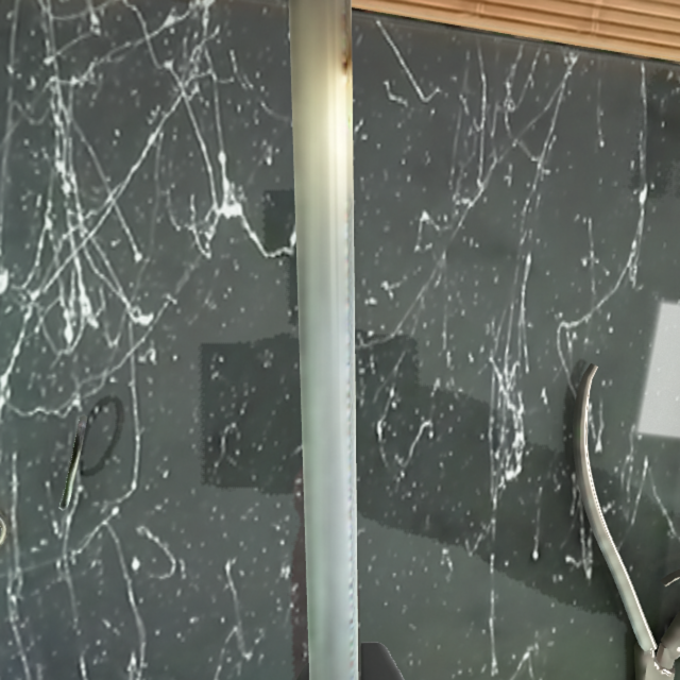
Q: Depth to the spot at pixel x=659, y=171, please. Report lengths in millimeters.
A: 182 mm
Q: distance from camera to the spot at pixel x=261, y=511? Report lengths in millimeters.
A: 190 mm
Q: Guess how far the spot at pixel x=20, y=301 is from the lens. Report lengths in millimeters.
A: 181 mm
